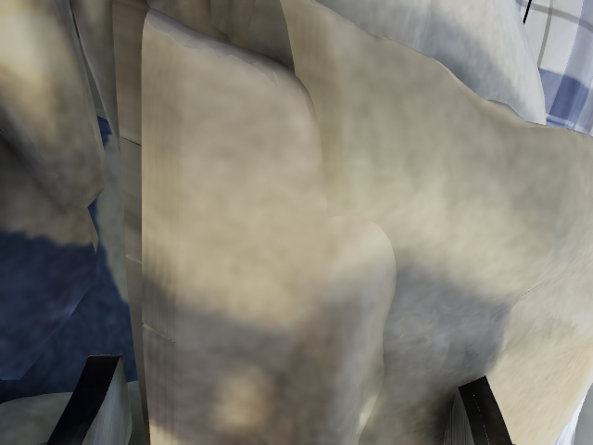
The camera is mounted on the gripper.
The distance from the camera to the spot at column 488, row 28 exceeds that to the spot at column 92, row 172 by 39 millimeters.
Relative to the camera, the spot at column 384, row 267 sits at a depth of 108 millimeters.
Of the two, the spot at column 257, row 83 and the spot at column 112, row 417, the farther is the spot at column 112, row 417.
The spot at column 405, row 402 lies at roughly 134 millimeters from the camera.
